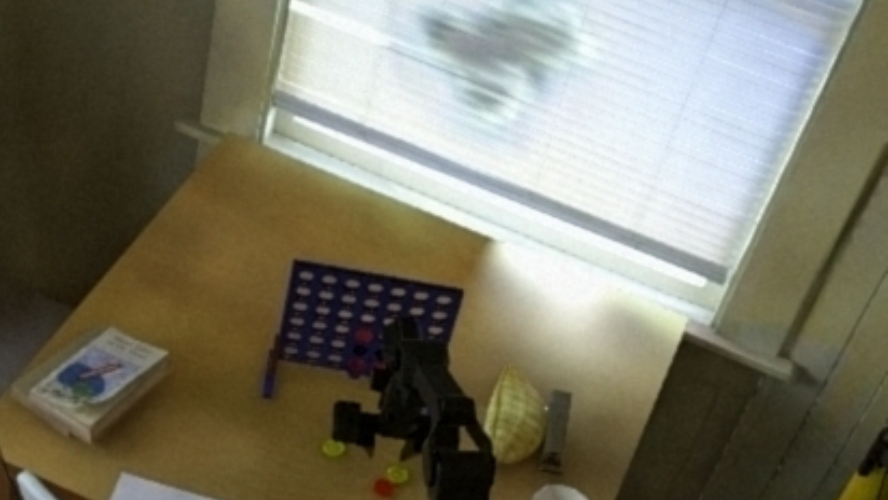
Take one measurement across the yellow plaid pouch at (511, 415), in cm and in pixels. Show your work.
Real size ≈ 9.2 cm
Edge pixels: (487, 415), (545, 415)
Apparent size = 545 − 487 = 58 px
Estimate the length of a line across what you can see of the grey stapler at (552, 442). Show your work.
Real size ≈ 13.5 cm
Edge pixels: (549, 471), (559, 390)
Apparent size = √((559 − 549)² + (471 − 390)²) = 82 px
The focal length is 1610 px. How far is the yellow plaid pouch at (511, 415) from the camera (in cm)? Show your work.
Depth = focal length × real size ÷ apparent size = 1610 × 9.2 ÷ 58 = 255.4 cm
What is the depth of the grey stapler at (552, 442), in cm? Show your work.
Depth = focal length × real size ÷ apparent size = 1610 × 13.5 ÷ 82 = 265.1 cm
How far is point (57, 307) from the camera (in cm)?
294.5
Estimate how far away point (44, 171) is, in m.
3.279
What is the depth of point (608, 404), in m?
2.636
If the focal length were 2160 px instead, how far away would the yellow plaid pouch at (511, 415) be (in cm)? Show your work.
Depth = focal length × real size ÷ apparent size = 2160 × 9.2 ÷ 58 = 342.6 cm
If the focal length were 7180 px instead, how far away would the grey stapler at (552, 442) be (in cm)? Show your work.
Depth = focal length × real size ÷ apparent size = 7180 × 13.5 ÷ 82 = 1182.1 cm
